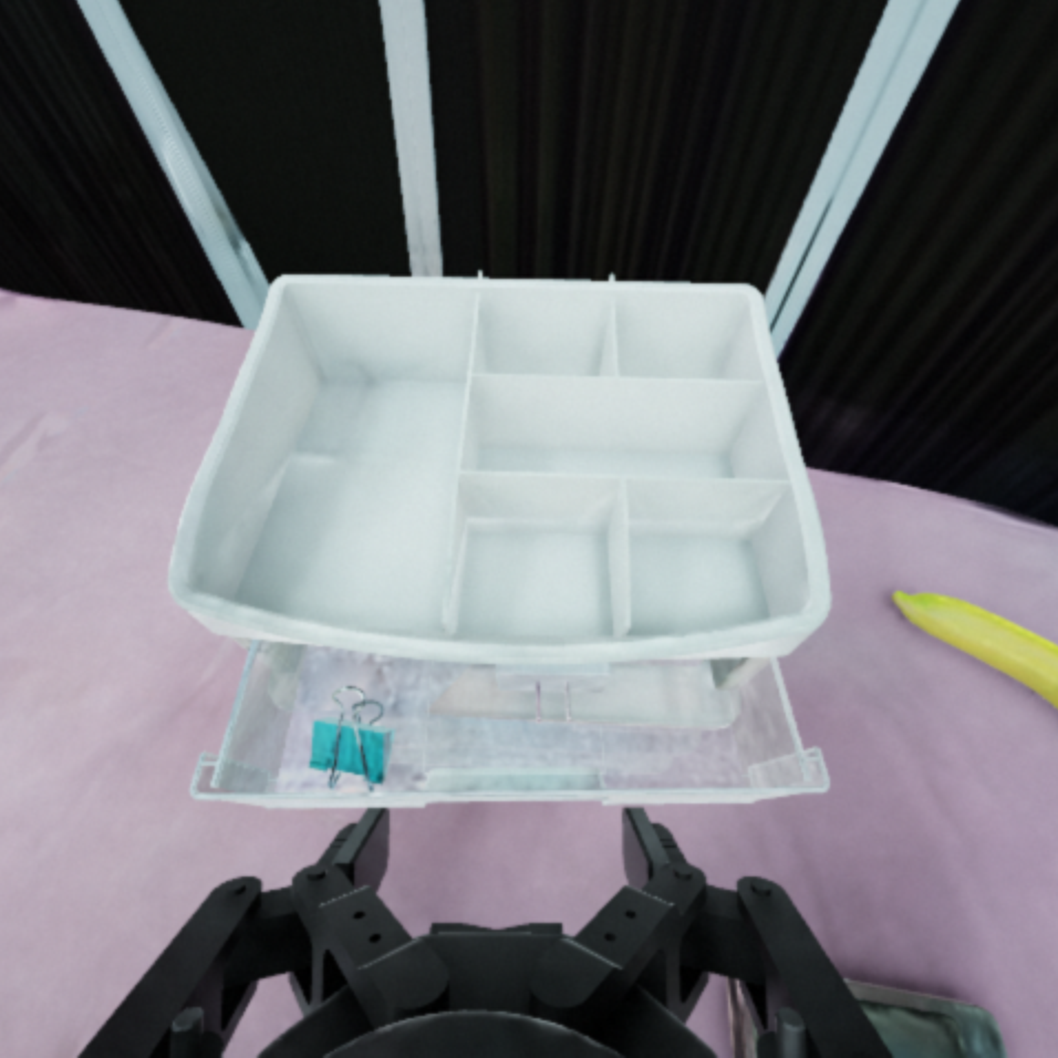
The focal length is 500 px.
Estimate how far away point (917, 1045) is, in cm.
24.0
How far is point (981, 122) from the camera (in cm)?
42.4
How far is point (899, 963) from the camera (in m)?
0.28
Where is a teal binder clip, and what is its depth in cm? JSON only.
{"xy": [344, 751], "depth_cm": 20.5}
